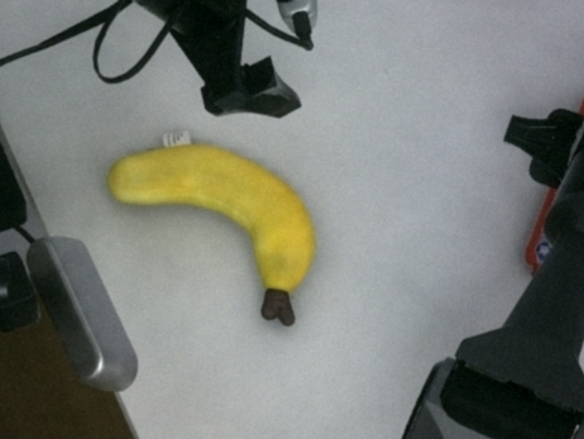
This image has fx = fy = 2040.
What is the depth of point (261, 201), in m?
1.521
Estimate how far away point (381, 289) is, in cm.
153.5
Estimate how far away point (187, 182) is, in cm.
153.9
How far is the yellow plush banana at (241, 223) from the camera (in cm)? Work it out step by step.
True size ≈ 15.4 cm
Opposite edges: (151, 150), (304, 274)
Size in pixels = √((304 - 151)² + (274 - 150)²) = 197 px
Distance = focal length · true size / size in pixels = 2040 · 15.4 / 197 = 159.5 cm
